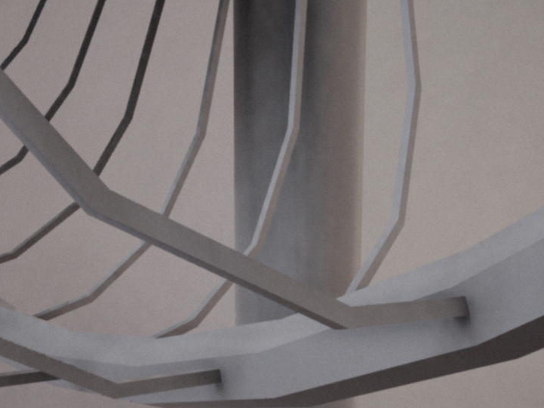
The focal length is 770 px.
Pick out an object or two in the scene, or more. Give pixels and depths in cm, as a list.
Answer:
- standing fan [364, 340]: 6.9 cm

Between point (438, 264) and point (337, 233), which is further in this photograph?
point (337, 233)

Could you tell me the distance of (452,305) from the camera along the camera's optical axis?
59 millimetres

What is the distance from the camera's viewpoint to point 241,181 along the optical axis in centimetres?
18.1

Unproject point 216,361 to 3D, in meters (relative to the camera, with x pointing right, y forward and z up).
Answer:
(-0.006, 0.087, -0.018)

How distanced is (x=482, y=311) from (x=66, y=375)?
1.61 inches

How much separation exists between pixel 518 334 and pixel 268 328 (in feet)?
0.106

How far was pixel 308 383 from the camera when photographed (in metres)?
0.076

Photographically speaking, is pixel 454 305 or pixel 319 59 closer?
pixel 454 305

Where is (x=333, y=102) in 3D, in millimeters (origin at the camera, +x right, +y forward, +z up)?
(14, 172, 23)

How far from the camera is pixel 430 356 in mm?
64

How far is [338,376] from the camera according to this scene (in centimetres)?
7.3

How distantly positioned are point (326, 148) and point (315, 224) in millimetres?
17

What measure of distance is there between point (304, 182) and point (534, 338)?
11.6 centimetres

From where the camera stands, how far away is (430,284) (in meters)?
0.065

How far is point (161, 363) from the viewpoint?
0.096 m

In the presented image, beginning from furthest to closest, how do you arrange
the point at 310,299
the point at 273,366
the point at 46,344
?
the point at 46,344 > the point at 273,366 > the point at 310,299

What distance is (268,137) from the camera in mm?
173
